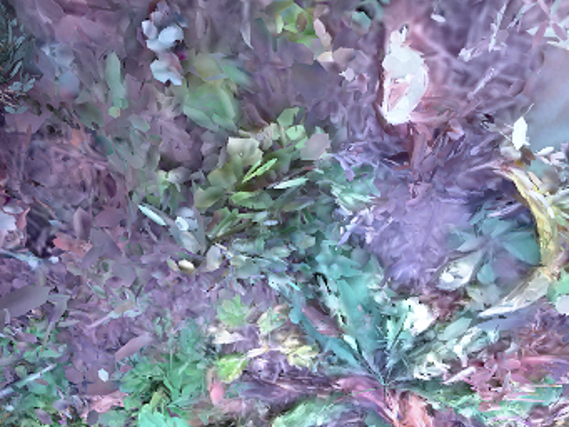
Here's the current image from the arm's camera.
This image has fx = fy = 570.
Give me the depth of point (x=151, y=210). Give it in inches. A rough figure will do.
16 inches
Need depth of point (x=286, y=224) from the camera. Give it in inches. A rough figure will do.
17 inches
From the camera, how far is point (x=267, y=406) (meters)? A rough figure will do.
0.51 meters
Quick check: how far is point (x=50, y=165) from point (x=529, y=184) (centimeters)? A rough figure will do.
35 centimeters
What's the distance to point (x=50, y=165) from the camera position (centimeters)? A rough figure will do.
47 centimeters
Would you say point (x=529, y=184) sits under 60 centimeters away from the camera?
yes
